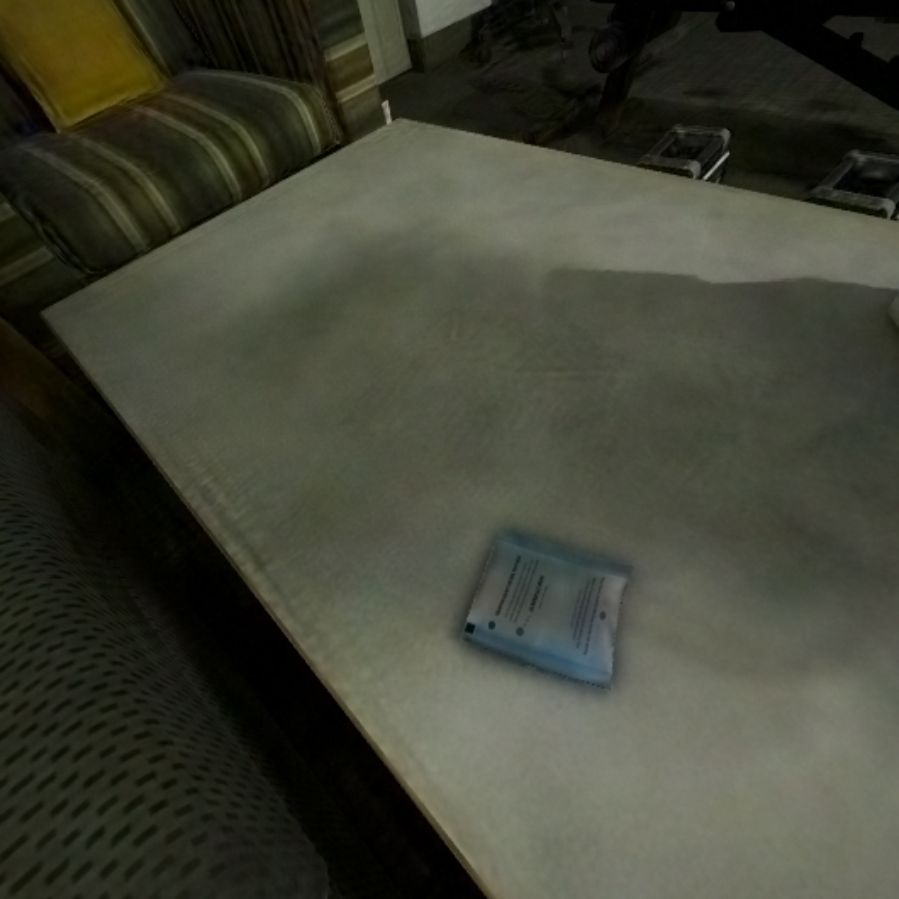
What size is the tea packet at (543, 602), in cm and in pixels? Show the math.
True span ≈ 7.3 cm
Edge pixels: (480, 583), (617, 626)
Apparent span = √((617 − 480)² + (626 − 583)²) = 144 px
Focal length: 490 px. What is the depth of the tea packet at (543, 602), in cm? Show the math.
Distance = focal length × true span / apparent span = 490 × 7.3 / 144 = 24.8 cm
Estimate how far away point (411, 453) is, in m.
0.342
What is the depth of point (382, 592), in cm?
28.2
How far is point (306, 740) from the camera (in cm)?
64.6
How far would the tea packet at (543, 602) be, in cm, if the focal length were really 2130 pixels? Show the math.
Distance = focal length × true span / apparent span = 2130 × 7.3 / 144 = 108.0 cm
